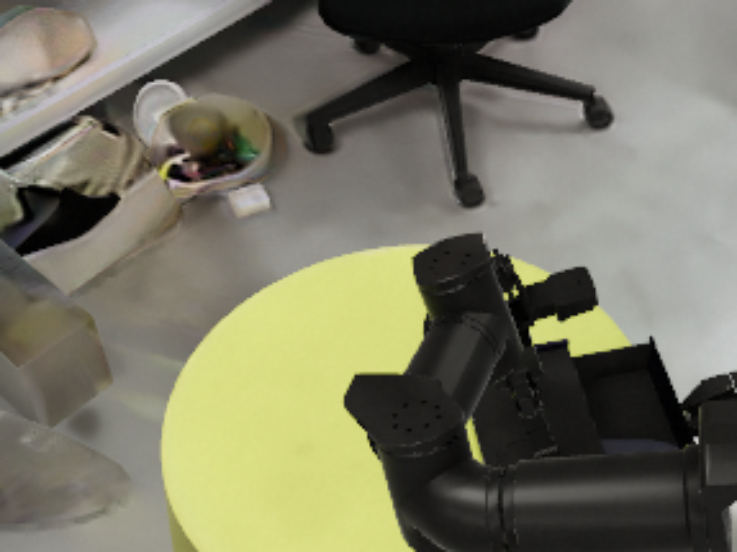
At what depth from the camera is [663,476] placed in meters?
1.12

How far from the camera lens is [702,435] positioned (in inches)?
43.35

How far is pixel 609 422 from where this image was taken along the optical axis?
1783 millimetres

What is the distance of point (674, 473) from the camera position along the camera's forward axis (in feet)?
3.69

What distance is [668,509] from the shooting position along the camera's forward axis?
1116mm

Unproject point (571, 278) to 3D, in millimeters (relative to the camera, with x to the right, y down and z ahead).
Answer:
(218, 3, 1575)

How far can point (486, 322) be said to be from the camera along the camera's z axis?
141.2cm

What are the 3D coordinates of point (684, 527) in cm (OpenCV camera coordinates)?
(24.4, 19.5, 111.5)

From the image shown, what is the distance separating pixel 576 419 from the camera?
1.71m

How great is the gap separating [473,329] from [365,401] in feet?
0.61

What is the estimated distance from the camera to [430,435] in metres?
1.19

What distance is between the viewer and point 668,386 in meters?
1.74

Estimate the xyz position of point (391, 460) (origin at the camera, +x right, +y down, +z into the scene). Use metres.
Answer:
(0.019, 0.151, 1.201)
